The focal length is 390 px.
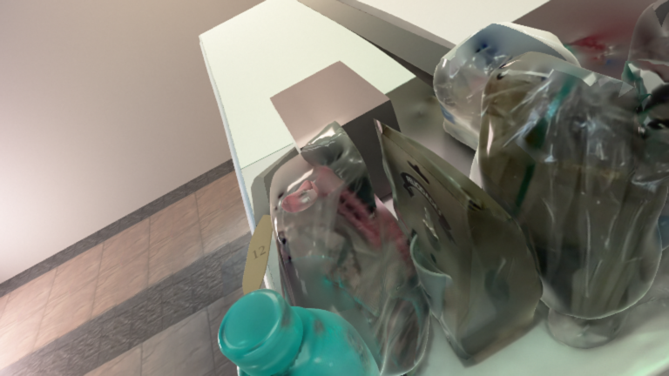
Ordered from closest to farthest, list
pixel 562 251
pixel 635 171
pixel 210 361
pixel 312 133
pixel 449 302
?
1. pixel 635 171
2. pixel 562 251
3. pixel 449 302
4. pixel 312 133
5. pixel 210 361

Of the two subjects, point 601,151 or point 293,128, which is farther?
point 293,128

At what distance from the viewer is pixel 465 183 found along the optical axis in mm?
264

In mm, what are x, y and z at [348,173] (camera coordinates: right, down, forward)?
(10, -10, 272)

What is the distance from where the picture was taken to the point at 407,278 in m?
0.326

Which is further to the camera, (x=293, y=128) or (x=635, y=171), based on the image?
(x=293, y=128)

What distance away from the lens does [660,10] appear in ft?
1.194

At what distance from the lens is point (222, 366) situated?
6.048ft

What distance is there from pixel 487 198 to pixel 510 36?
138 mm

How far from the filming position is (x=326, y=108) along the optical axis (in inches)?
19.10

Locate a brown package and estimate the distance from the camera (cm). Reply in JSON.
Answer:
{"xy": [469, 249], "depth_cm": 25.0}

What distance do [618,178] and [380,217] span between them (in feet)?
0.529

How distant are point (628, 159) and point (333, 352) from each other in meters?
0.204

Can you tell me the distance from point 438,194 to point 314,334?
0.410ft

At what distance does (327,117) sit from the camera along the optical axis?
18.36 inches

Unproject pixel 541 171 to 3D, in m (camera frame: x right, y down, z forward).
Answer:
(0.141, -0.012, 0.265)

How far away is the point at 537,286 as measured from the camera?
0.307 m

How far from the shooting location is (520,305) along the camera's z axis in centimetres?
31.6
